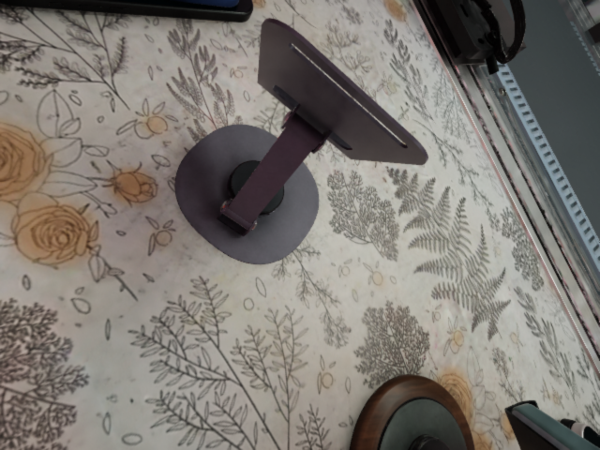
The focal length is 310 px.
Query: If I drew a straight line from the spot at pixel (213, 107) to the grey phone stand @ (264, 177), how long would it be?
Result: 7.5 cm
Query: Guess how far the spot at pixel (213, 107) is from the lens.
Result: 18.9 cm
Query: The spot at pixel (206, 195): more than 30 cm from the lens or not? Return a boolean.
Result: False
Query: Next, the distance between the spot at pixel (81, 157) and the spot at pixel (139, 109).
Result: 4.0 cm
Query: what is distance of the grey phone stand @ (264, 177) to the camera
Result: 14.6 cm
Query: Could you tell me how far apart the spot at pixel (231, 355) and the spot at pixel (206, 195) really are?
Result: 8.5 cm
